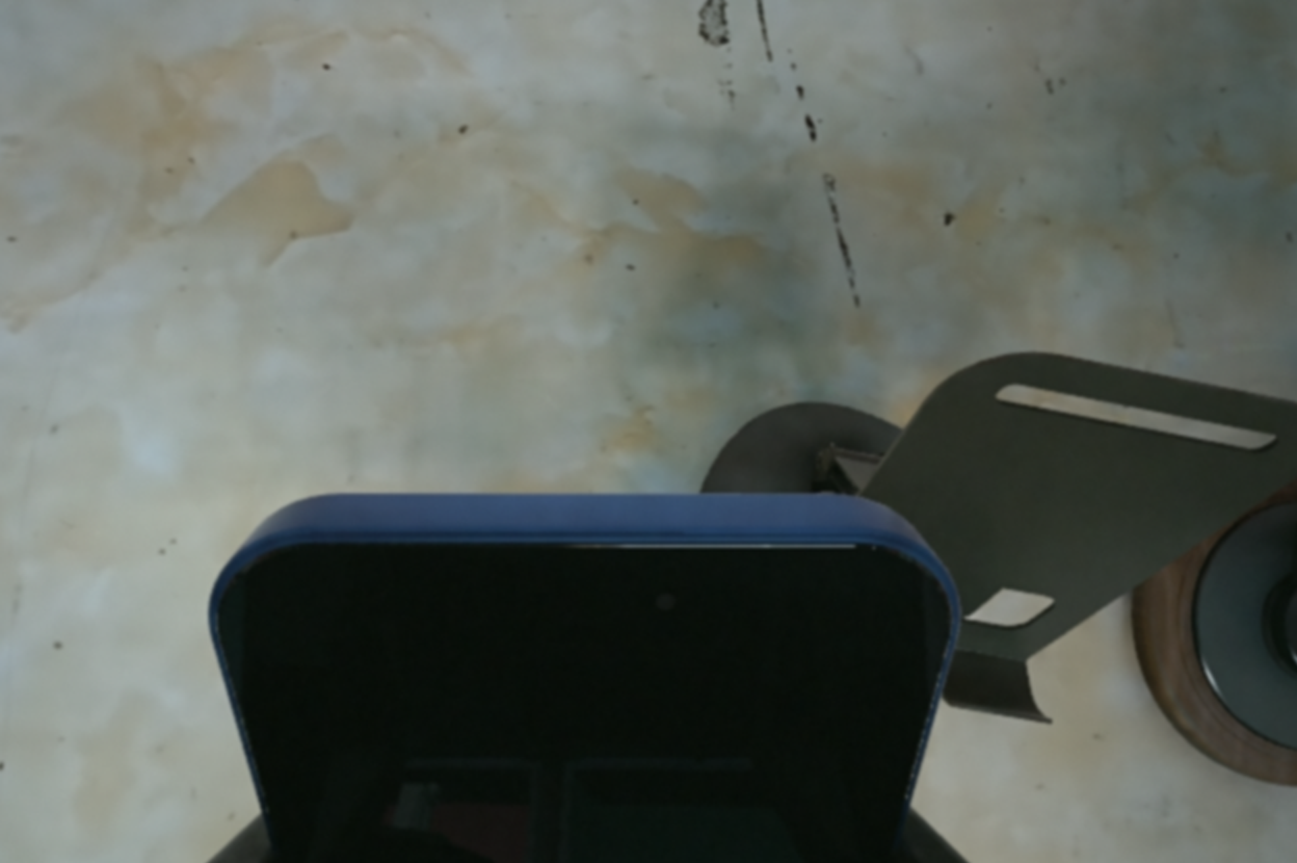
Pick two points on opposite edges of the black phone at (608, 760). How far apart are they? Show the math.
Real size ~ 7.0 cm
Edges: (246, 760), (923, 760)
Apparent size = 923 - 246 = 677 px
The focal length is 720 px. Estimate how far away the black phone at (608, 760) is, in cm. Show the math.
Distance from the camera = focal length * real size / apparent size = 720 * 7.0 / 677 = 7.4 cm
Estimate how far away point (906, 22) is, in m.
0.228
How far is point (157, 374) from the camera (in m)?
0.207
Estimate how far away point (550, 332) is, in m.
0.214
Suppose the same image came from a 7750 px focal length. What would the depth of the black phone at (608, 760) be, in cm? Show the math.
Distance from the camera = focal length * real size / apparent size = 7750 * 7.0 / 677 = 80.1 cm
